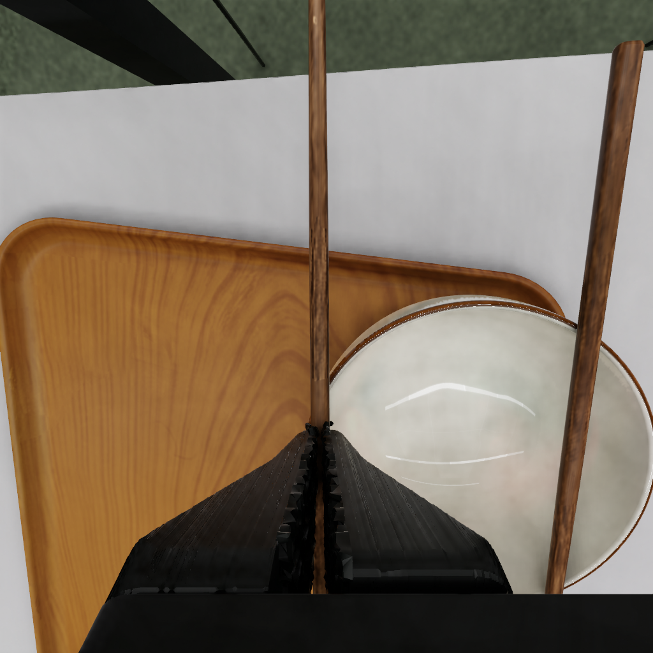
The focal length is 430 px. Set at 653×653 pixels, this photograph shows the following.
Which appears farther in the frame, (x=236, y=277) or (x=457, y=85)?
(x=236, y=277)

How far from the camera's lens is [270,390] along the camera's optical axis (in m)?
0.218

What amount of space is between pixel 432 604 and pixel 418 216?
16.4 cm

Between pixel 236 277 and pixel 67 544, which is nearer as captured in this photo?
pixel 236 277

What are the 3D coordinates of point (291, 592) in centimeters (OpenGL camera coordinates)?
(-0.5, -3.9, -6.4)

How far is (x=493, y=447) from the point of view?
201mm

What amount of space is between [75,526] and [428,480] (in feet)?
0.674

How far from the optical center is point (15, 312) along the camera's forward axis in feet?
0.692

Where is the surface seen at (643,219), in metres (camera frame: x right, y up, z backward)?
(0.134, 0.045, -0.183)

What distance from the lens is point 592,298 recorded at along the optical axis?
123 millimetres

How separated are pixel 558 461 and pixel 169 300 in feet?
0.615

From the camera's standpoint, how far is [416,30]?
70.7cm

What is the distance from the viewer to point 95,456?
23.8 centimetres

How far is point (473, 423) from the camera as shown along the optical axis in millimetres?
203

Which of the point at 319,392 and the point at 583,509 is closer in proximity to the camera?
the point at 319,392

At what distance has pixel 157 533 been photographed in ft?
0.197

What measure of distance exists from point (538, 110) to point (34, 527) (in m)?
0.330

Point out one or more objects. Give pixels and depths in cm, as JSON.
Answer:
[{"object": "brown wooden chopstick", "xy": [583, 391], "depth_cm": 13.0}]
